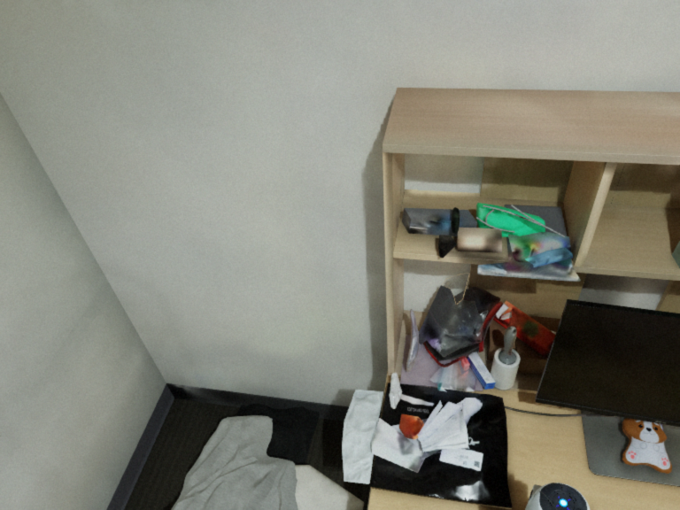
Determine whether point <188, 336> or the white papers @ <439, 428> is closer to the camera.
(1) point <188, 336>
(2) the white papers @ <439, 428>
2
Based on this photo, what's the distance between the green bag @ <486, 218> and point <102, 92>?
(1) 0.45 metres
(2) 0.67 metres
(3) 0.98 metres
3
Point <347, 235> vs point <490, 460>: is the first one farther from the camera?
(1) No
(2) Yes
2
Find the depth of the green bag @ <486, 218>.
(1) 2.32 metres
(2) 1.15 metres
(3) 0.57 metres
2
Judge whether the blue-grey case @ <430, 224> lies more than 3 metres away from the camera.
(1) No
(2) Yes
1
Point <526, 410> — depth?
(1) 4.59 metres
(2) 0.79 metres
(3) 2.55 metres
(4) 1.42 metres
4
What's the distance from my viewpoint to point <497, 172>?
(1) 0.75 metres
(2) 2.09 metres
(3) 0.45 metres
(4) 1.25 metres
4
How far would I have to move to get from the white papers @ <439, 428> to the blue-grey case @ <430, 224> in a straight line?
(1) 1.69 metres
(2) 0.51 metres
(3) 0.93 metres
2
